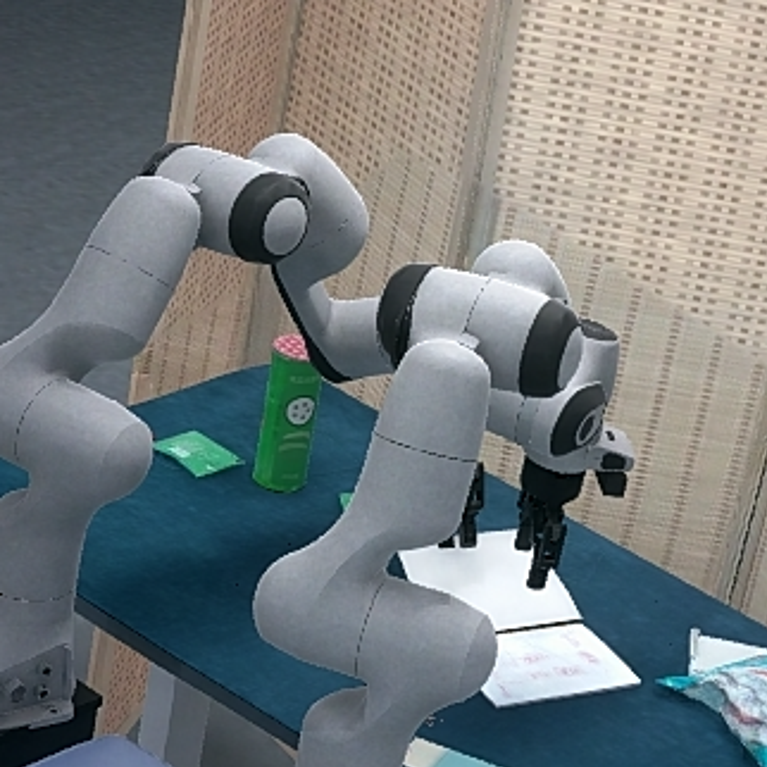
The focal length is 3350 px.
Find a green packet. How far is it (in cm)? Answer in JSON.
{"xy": [201, 456], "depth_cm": 439.6}
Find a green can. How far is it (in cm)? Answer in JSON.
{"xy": [287, 427], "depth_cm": 432.7}
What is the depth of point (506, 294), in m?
3.436
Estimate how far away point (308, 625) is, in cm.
338.4
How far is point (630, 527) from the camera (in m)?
4.780
